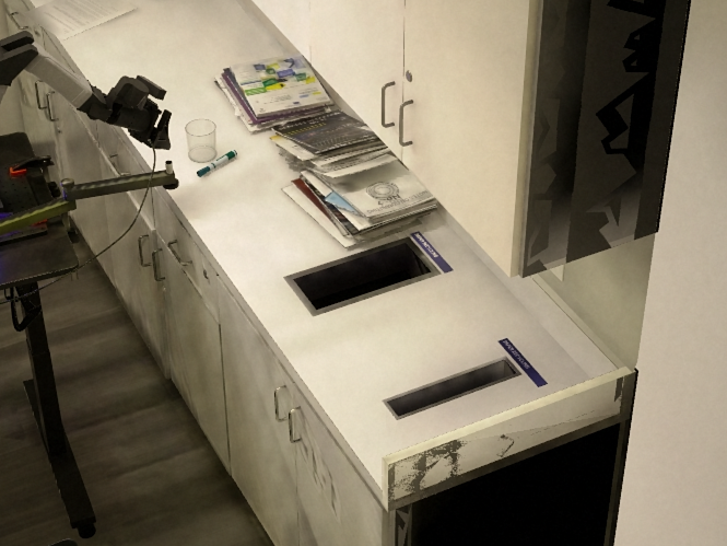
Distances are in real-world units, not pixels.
1. how far between the spot at column 351, row 32 and the spot at column 462, row 141
Roughly is fine.
0.5 meters
2. Less than 3 meters between the lens and the spot at column 270, row 506? Yes or no?
no
3. The spot at column 462, row 141 and the spot at column 328, row 474: which is further from the camera?
the spot at column 328, row 474
4. What's the depth of the spot at column 266, row 116 in this frame? Roughly is fine.
4.4 meters
5. How far away from the viewer does the spot at column 626, row 122 sit? Roughly is fine.
3.0 meters
6. i need the depth for the spot at column 351, row 32
Roughly is fine.
3.5 meters
